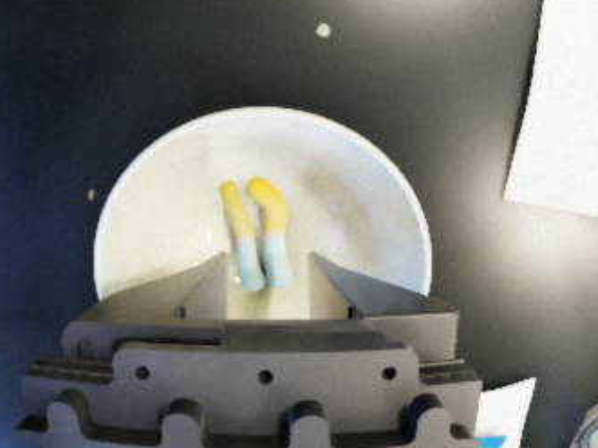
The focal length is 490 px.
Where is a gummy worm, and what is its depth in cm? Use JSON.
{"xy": [242, 232], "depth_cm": 20.3}
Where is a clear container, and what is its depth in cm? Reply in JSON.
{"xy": [589, 436], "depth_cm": 24.6}
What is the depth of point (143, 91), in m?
0.21
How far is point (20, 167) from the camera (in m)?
0.21
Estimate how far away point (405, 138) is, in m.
0.21
